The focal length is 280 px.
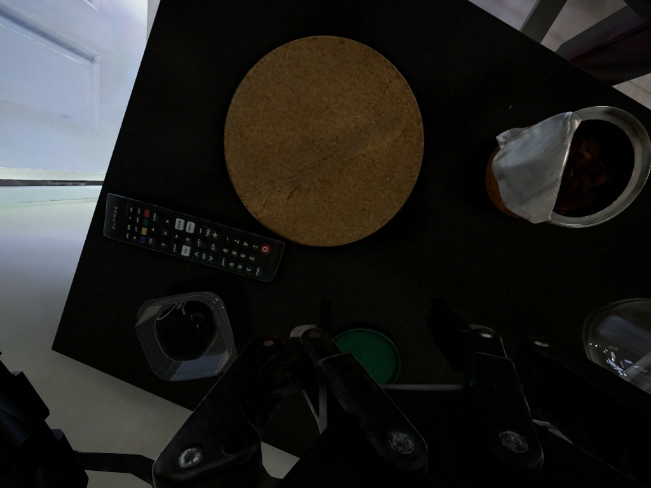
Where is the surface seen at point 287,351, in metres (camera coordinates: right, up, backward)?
(-0.016, -0.044, -0.114)

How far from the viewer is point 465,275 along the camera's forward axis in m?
0.285

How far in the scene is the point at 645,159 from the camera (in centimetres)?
19.9

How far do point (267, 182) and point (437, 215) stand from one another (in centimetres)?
16.7

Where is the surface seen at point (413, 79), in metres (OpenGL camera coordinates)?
(0.079, 0.147, -0.247)

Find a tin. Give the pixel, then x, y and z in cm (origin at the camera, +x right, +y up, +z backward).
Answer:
[538, 152], at (14.8, 6.4, -19.3)

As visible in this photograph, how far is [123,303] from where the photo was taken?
303mm

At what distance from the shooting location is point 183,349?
26.2 cm

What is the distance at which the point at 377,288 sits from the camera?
0.291 meters

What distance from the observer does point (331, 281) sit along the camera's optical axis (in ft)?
0.954

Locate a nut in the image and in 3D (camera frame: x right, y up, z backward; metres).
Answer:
[581,159], at (0.204, 0.068, -0.220)

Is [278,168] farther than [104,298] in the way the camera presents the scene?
No

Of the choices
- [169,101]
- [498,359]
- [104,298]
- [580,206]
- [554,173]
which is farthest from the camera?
[104,298]

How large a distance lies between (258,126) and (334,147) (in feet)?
0.233

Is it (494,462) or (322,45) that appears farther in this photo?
(322,45)

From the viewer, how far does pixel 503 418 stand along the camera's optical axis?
70 mm

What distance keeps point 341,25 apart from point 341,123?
0.269 feet

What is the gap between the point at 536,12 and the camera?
0.765m

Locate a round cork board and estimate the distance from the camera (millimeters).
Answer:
[306, 102], 245 millimeters

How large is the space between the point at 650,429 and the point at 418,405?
5.7 cm

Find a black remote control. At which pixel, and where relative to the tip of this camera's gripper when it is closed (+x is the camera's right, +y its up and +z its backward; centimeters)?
(239, 248), offset (-11.4, 3.6, -9.9)
